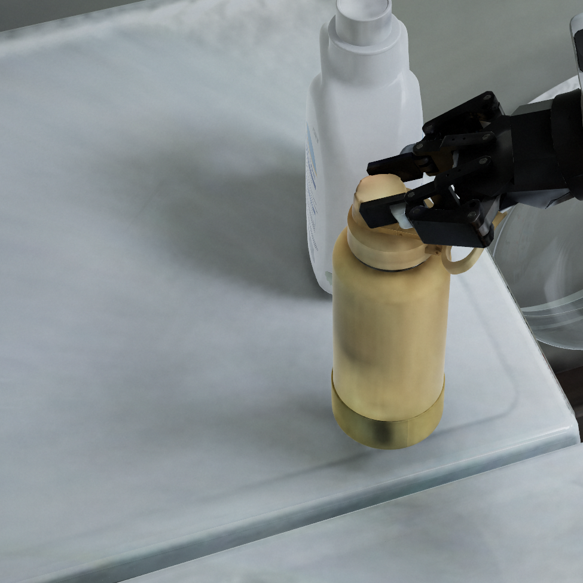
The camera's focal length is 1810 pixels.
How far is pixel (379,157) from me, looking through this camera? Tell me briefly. Looks like 151 centimetres.
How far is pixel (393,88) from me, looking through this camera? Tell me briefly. Looks like 151 centimetres.
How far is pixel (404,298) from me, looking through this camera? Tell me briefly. Looks like 135 centimetres.
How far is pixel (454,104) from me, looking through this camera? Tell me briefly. Looks like 239 centimetres.
